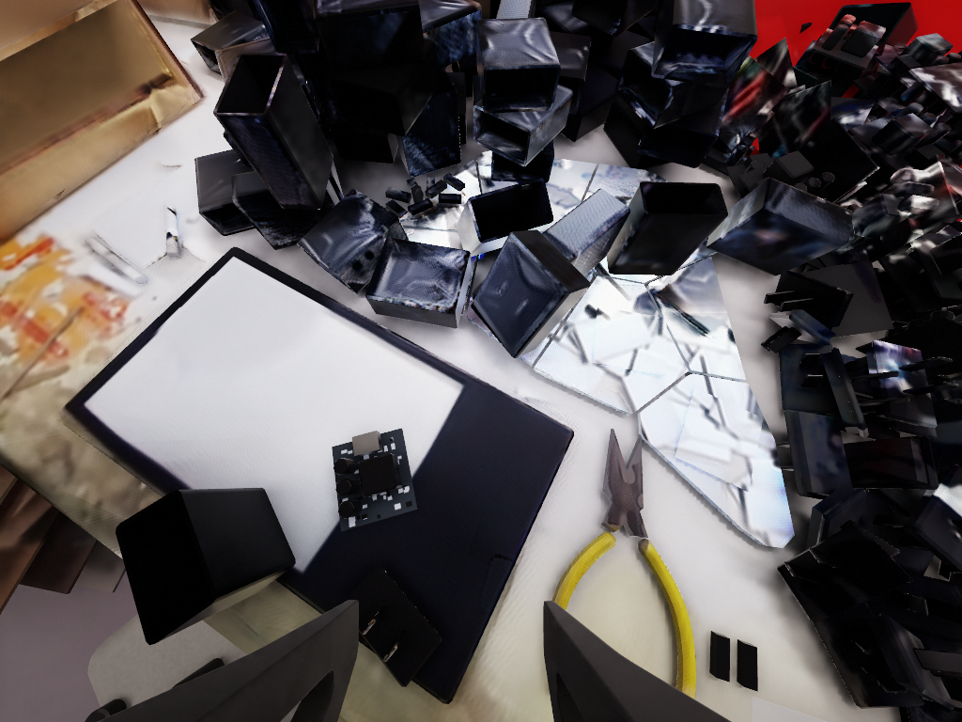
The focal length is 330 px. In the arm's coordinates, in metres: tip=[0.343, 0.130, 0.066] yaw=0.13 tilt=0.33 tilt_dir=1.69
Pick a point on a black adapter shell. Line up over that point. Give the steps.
Black adapter shell: pixel (237, 533)
Going straight down, the gripper lands at: (463, 561)
Offset right in the picture: about -0.091 m
Offset up in the picture: about 0.016 m
Picture right, in the arm's axes = (cos(yaw), sin(yaw)) = (cos(0.13), sin(0.13)) = (0.992, 0.130)
Picture up, in the arm's axes = (-sin(yaw), cos(yaw)) = (-0.130, 0.992)
Move = offset right * picture right + offset up * picture up = -0.091 * (0.992, 0.130) + 0.016 * (-0.130, 0.992) = (-0.092, 0.004) m
Target = tip + move = (0.343, 0.130) + (-0.092, 0.004) = (0.251, 0.134) m
Length of the move = sqrt((-0.092)^2 + 0.004^2) = 0.092 m
Lined up already (within 0.02 m)? 0.092 >= 0.02, so no
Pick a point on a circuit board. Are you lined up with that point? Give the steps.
Circuit board: pixel (384, 478)
Going straight down, the gripper lands at: (463, 561)
Offset right in the picture: about -0.037 m
Offset up in the picture: about 0.037 m
Picture right, in the arm's axes = (cos(yaw), sin(yaw)) = (cos(0.13), sin(0.13)) = (0.992, 0.130)
Picture up, in the arm's axes = (-sin(yaw), cos(yaw)) = (-0.130, 0.992)
Move = offset right * picture right + offset up * picture up = -0.037 * (0.992, 0.130) + 0.037 * (-0.130, 0.992) = (-0.042, 0.032) m
Target = tip + move = (0.343, 0.130) + (-0.042, 0.032) = (0.301, 0.162) m
Length of the move = sqrt((-0.042)^2 + 0.032^2) = 0.053 m
Lined up (within 0.02 m)? 0.053 >= 0.02, so no
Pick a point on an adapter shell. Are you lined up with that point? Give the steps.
Adapter shell: pixel (704, 126)
Going straight down, the gripper lands at: (463, 561)
Offset right in the picture: about 0.148 m
Offset up in the picture: about 0.246 m
Picture right, in the arm's axes = (cos(yaw), sin(yaw)) = (cos(0.13), sin(0.13)) = (0.992, 0.130)
Picture up, in the arm's axes = (-sin(yaw), cos(yaw)) = (-0.130, 0.992)
Move = offset right * picture right + offset up * picture up = 0.148 * (0.992, 0.130) + 0.246 * (-0.130, 0.992) = (0.115, 0.263) m
Target = tip + move = (0.343, 0.130) + (0.115, 0.263) = (0.458, 0.393) m
Length of the move = sqrt(0.115^2 + 0.263^2) = 0.287 m
Lined up (within 0.02 m)? 0.287 >= 0.02, so no
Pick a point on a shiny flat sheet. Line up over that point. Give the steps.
Shiny flat sheet: pixel (713, 433)
Going straight down, the gripper lands at: (463, 561)
Offset right in the picture: about 0.134 m
Offset up in the picture: about 0.060 m
Picture right, in the arm's axes = (cos(yaw), sin(yaw)) = (cos(0.13), sin(0.13)) = (0.992, 0.130)
Picture up, in the arm's axes = (-sin(yaw), cos(yaw)) = (-0.130, 0.992)
Move = offset right * picture right + offset up * picture up = 0.134 * (0.992, 0.130) + 0.060 * (-0.130, 0.992) = (0.125, 0.077) m
Target = tip + move = (0.343, 0.130) + (0.125, 0.077) = (0.468, 0.207) m
Length of the move = sqrt(0.125^2 + 0.077^2) = 0.147 m
Lined up already (within 0.02 m)? 0.147 >= 0.02, so no
